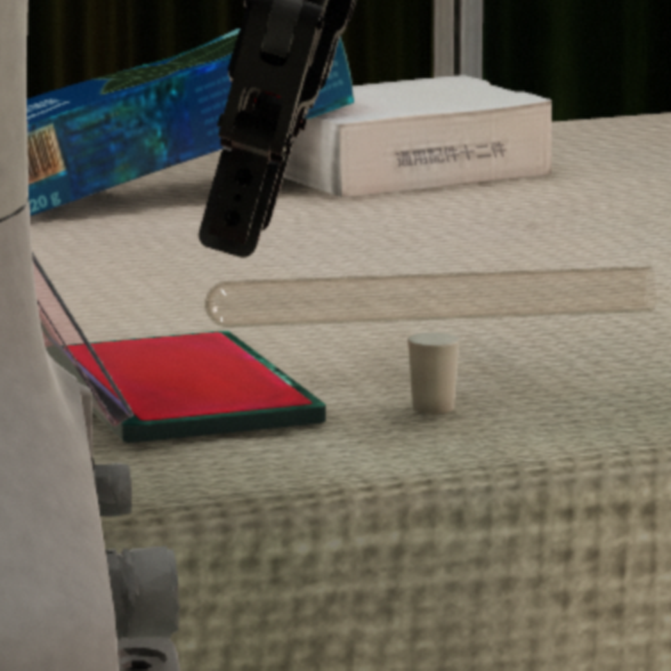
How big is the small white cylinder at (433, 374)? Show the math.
Real span ≈ 3.1 cm
Opposite edges: (433, 332), (433, 414)
Span in the image = 414 - 332 = 82 px
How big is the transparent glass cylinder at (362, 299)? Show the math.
Real span ≈ 19.4 cm
Opposite edges: (204, 305), (656, 289)
Span in the image = √((656 - 204)² + (305 - 289)²) = 452 px
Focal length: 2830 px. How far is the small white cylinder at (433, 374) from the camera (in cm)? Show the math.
Distance from the camera = focal length · real span / span in the image = 2830 · 3.1 / 82 = 107.0 cm
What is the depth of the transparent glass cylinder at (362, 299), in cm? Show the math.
Distance from the camera = focal length · real span / span in the image = 2830 · 19.4 / 452 = 121.5 cm
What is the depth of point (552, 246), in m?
1.358
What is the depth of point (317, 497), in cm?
98.5
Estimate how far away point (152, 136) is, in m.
1.437
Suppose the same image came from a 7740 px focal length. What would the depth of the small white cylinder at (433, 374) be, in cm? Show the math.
Distance from the camera = focal length · real span / span in the image = 7740 · 3.1 / 82 = 292.6 cm
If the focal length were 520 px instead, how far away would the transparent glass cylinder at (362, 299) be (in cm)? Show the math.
Distance from the camera = focal length · real span / span in the image = 520 · 19.4 / 452 = 22.3 cm
